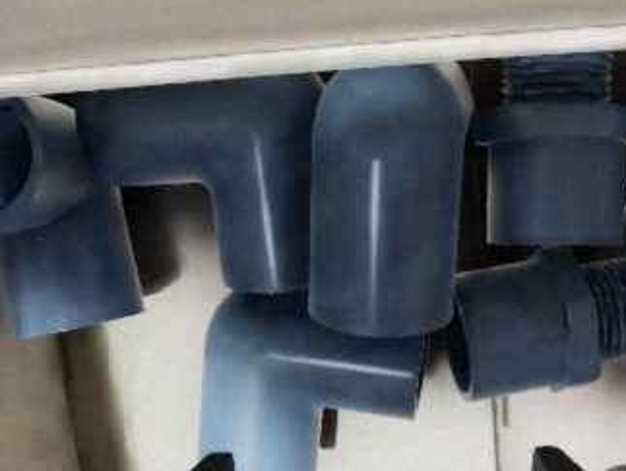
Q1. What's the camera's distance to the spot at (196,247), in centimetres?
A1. 20.6 centimetres

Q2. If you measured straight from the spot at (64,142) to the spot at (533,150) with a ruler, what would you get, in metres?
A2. 0.084 metres

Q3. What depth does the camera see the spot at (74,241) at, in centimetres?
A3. 18.2 centimetres

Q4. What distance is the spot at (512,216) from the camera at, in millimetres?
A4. 167 millimetres

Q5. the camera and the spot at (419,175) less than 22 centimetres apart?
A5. Yes

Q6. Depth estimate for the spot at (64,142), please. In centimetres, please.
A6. 17.0 centimetres

